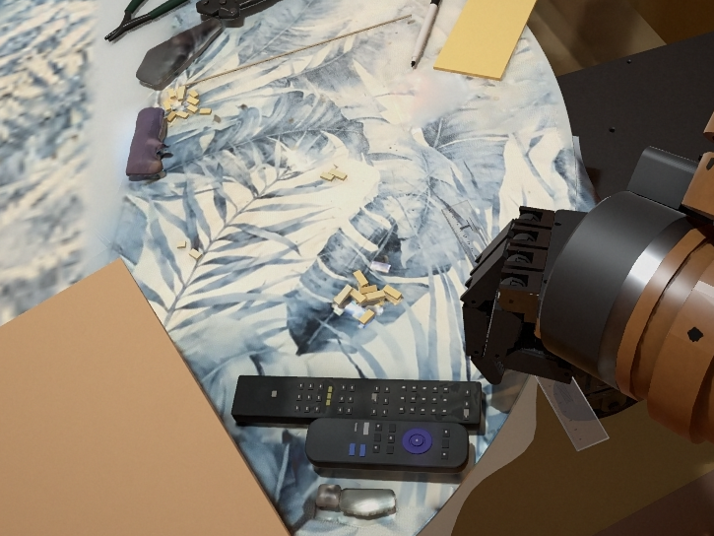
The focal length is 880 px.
- Work out how far the long black remote control @ [455, 399] is from the short black remote control @ [331, 440]. Answer in a sentence.
- distance from the long black remote control @ [455, 399] to the short black remote control @ [331, 440] is roughly 4.5 in
- Which of the two, the dark grey elongated slab @ [158, 68] or the grey gadget @ [347, 501], is further from the camera? Answer in a sentence.
- Seen from the camera, of the dark grey elongated slab @ [158, 68] and the grey gadget @ [347, 501] the further one is the dark grey elongated slab.
- distance from camera to the long black remote control @ [455, 399]? Answer in a sentence.
- Looking through the camera, the long black remote control @ [455, 399] is about 30.2 in away.
- Which is closer to where the photo was taken from, the short black remote control @ [331, 440] or the green pliers @ [224, 4]? Answer in a sentence.
- Depth-wise, of the short black remote control @ [331, 440] and the green pliers @ [224, 4], the nearer is the short black remote control.
- Check: the yellow board @ [475, 42] nearer than 20 in to camera? (Y/N)
- N.
